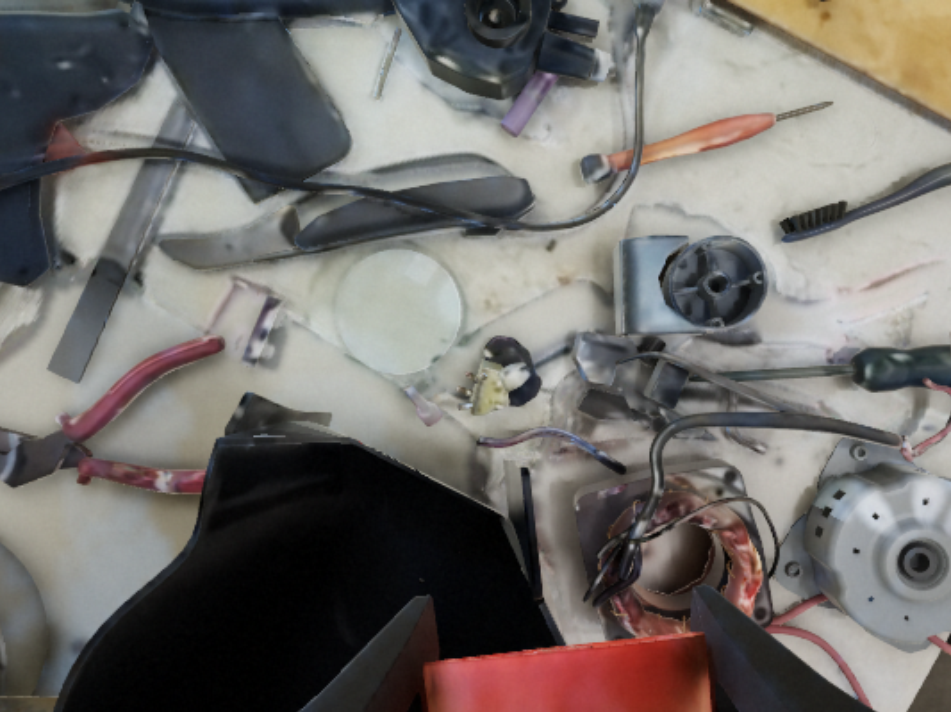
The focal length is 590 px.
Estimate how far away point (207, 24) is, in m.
0.28
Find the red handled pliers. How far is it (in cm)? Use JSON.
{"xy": [25, 466], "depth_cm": 28.4}
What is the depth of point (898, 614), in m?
0.25
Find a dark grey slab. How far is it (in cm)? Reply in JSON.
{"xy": [257, 95], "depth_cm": 28.1}
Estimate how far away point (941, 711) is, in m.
0.95
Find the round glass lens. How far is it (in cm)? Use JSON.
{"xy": [396, 318], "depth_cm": 27.9}
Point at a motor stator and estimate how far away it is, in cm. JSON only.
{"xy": [598, 509], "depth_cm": 25.6}
